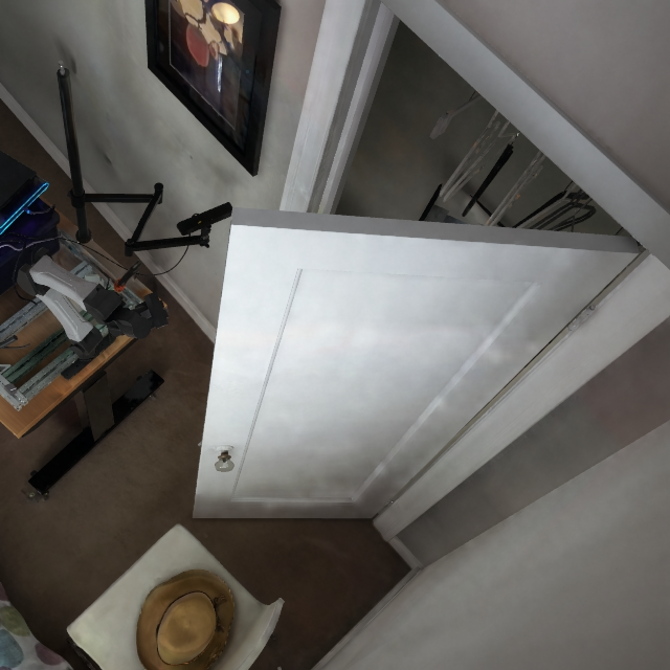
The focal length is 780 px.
depth order the hat at (186,634) vs pixel (328,580) - farther	pixel (328,580)
depth order pixel (49,615) vs the closet door at (420,329) - farther	pixel (49,615)
depth order pixel (474,49) vs pixel (22,309) - farther	pixel (22,309)
depth order pixel (18,579) vs pixel (494,7) - farther	pixel (18,579)
